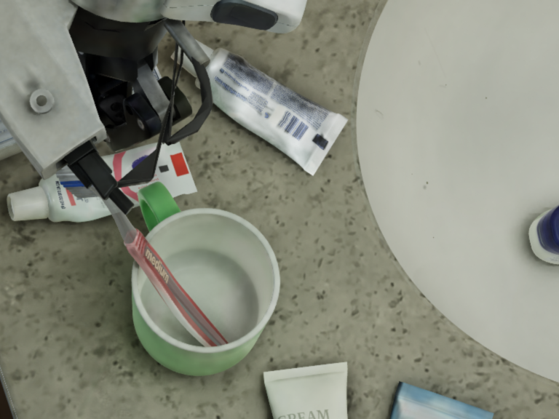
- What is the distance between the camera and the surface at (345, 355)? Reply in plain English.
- Along the camera's viewing axis, the surface at (345, 355) is 1.35 metres out.
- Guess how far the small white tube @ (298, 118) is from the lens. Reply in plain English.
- The small white tube @ (298, 118) has a depth from the camera of 1.37 metres.
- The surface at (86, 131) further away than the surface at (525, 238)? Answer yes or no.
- no
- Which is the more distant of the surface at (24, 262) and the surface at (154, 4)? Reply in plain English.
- Of the surface at (24, 262) and the surface at (154, 4), the more distant from the viewpoint is the surface at (24, 262).
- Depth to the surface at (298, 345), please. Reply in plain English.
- The z-distance from the camera to the surface at (298, 345) is 1.35 metres.
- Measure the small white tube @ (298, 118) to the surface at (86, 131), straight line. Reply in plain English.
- The 3D distance between the small white tube @ (298, 118) and the surface at (86, 131) comes to 0.27 metres.
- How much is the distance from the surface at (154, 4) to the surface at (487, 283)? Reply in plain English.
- The surface at (487, 283) lies at a distance from the surface at (154, 4) of about 0.42 metres.
